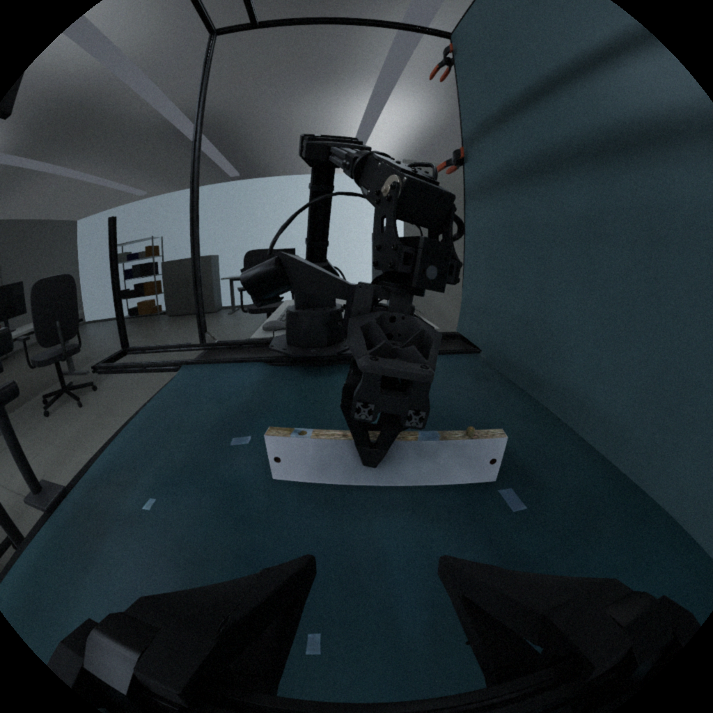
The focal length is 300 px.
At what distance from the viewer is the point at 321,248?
1.899ft

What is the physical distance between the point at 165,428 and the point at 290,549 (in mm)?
293

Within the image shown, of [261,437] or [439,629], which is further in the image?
[261,437]

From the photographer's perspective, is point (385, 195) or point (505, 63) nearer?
point (385, 195)

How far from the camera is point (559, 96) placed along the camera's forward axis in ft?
0.93

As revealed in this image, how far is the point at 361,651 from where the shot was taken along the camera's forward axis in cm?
13.0

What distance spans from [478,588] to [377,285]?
190 millimetres

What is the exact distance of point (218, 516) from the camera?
9.58 inches

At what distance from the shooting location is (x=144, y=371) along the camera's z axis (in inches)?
23.94

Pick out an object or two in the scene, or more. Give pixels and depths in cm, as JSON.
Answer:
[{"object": "wooden board", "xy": [446, 457], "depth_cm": 25.1}]

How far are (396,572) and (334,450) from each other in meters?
0.12

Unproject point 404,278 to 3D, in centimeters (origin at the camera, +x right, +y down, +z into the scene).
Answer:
(3.2, -5.2, 19.5)

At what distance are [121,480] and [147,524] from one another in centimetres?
9.4

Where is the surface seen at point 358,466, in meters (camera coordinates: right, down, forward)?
(0.002, 0.099, 0.259)

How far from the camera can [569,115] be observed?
0.28 meters

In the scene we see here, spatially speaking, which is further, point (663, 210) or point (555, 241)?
point (555, 241)

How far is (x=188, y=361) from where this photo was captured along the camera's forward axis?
0.62m

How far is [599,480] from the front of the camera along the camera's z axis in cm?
25.6
